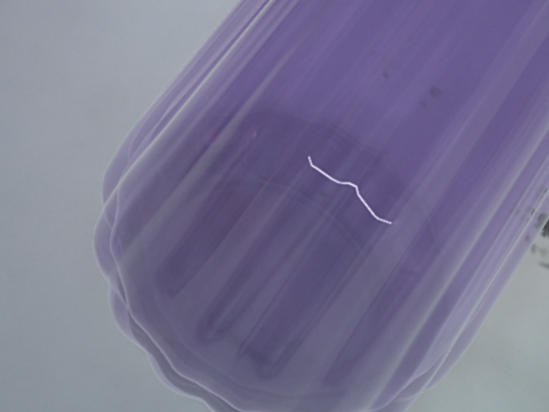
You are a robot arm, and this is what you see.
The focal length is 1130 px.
Q: Which of the spot at x=133, y=46 and the spot at x=138, y=359 is at the greater distance from the camera?
A: The spot at x=133, y=46
Q: In this photo, does the spot at x=57, y=64 lie less than 20 centimeters from the point the shot was taken from? (Y/N)
A: N
Q: Work out how far the spot at x=138, y=359 is from the spot at x=112, y=401.
A: 1.4 centimeters
Q: Which has the larger depth value, the spot at x=147, y=65 or the spot at x=6, y=256?
A: The spot at x=147, y=65
Q: Along the viewing direction, how far away is the spot at x=474, y=371?
A: 34.2 centimeters
Q: What's the camera depth reading for the spot at x=112, y=401?
A: 29.5 centimeters
